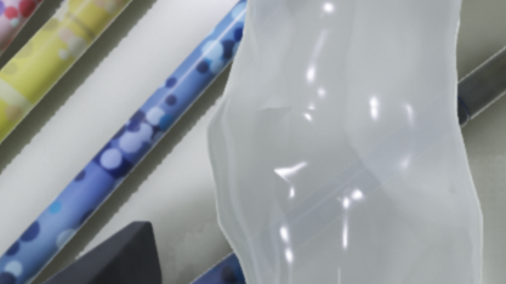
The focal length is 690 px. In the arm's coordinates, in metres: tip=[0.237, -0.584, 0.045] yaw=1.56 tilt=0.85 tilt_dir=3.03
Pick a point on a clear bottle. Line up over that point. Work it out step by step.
Clear bottle: at (317, 168)
Going straight down, the gripper lands at: (345, 263)
Offset right in the picture ≈ -0.008 m
Offset up in the picture ≈ 0.013 m
Picture right, in the arm's axes = (cos(yaw), sin(yaw)) = (cos(1.56), sin(1.56)) = (0.011, 1.000)
Picture up, in the arm's axes = (-sin(yaw), cos(yaw)) = (-1.000, 0.011)
Move = offset right · picture right + offset up · picture up = -0.008 · (0.011, 1.000) + 0.013 · (-1.000, 0.011) = (-0.013, -0.008) m
New position = tip + move = (0.237, -0.584) + (-0.013, -0.008) = (0.224, -0.592) m
Distance to move = √((-0.013)² + (-0.008)²) = 0.015 m
Lined up already (within 0.02 m)? 0.015 < 0.02, so yes
